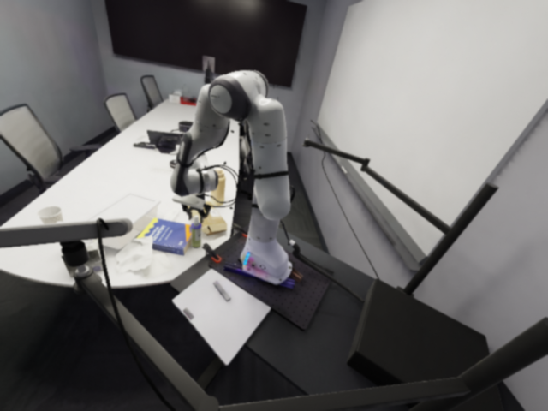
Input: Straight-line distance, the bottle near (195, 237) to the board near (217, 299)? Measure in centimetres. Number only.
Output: 42.5
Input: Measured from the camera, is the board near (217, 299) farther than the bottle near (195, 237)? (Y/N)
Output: N
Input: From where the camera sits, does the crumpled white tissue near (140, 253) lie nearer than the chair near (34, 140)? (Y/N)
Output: Y
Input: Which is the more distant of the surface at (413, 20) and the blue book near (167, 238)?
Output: surface at (413, 20)
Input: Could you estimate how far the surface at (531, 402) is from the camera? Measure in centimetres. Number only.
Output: 72.6
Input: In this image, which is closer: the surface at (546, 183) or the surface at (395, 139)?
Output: surface at (546, 183)
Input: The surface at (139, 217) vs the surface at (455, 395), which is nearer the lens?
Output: surface at (455, 395)
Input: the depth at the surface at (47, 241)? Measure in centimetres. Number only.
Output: 36.3
